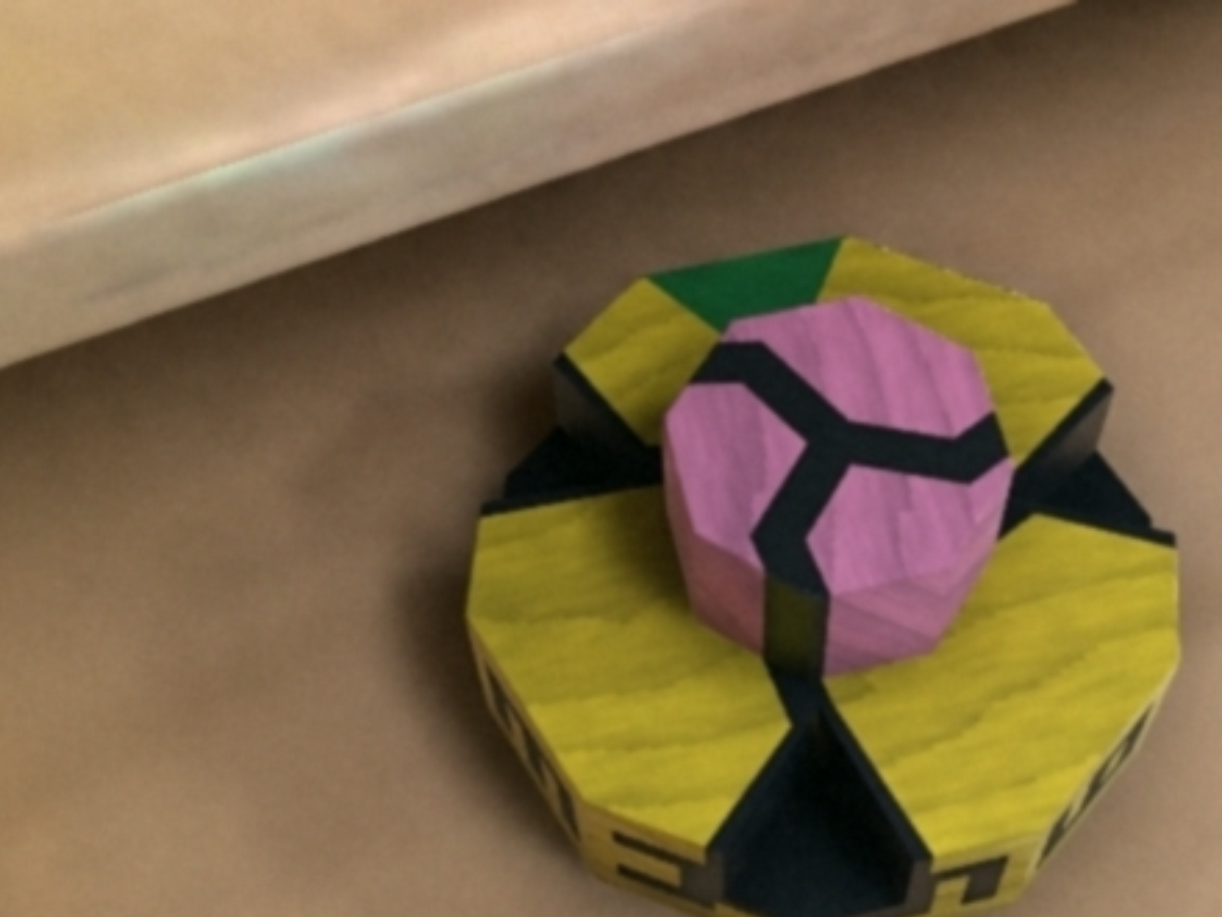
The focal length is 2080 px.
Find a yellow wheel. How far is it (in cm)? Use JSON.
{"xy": [748, 634], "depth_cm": 17.0}
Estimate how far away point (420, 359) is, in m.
0.208
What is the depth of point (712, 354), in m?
0.167
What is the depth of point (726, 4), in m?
0.124
